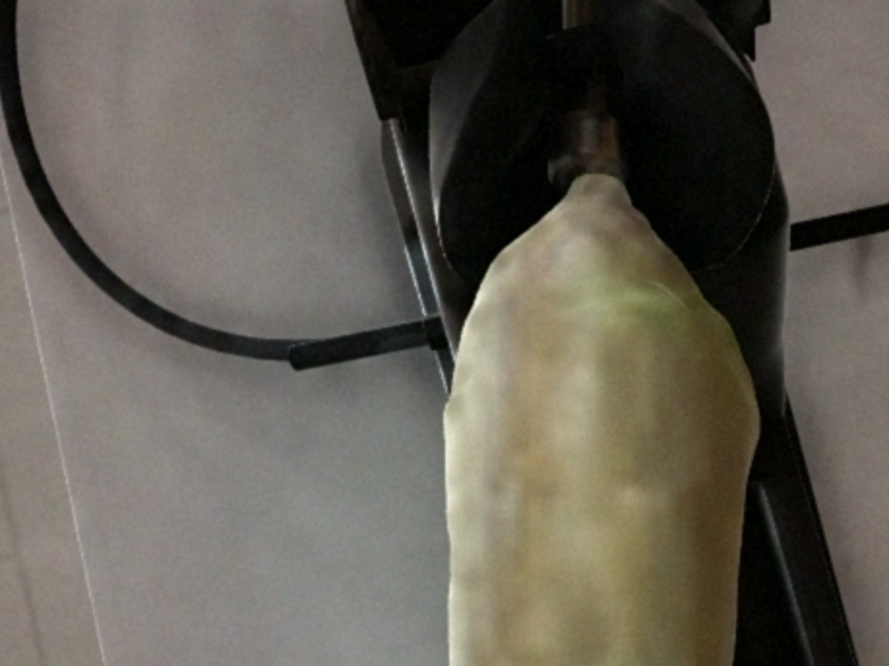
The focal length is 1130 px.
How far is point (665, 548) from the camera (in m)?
0.13
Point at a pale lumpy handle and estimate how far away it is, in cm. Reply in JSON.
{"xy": [576, 488], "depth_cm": 12.8}
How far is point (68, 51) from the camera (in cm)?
26.7
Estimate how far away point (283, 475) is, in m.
0.26
